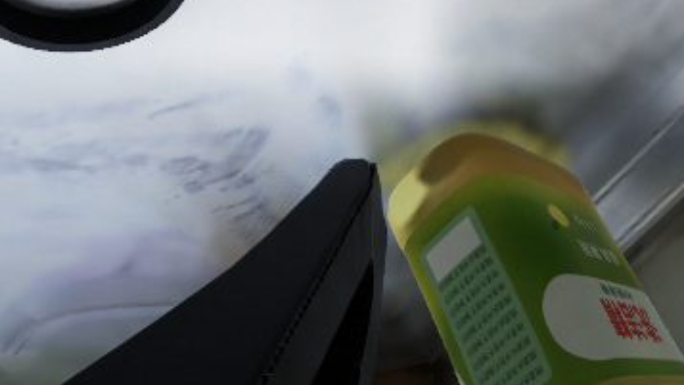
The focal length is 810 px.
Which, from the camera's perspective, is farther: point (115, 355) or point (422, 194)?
point (422, 194)

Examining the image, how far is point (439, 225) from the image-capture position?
39.6 centimetres

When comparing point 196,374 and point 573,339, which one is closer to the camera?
point 196,374

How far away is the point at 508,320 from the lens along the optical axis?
36.2cm

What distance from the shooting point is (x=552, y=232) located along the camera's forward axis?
1.276 feet

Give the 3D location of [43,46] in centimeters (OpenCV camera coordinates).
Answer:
(-8.9, -4.5, 26.5)

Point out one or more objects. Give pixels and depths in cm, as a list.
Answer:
- yellow dish soap bottle [577, 341]: 34.9 cm

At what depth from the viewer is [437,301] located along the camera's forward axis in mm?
392

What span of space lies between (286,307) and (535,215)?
33.5 cm

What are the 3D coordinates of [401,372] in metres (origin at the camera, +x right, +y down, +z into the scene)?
(0.052, 0.149, 0.695)

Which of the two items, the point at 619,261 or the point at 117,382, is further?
the point at 619,261

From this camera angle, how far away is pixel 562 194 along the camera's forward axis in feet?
1.433

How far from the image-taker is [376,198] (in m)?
0.103

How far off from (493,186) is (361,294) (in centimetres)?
29.8

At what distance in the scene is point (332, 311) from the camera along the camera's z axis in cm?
7.8

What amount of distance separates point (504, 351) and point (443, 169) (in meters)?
0.093

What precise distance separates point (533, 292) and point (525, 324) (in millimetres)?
15

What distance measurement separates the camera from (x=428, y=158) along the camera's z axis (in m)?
0.409
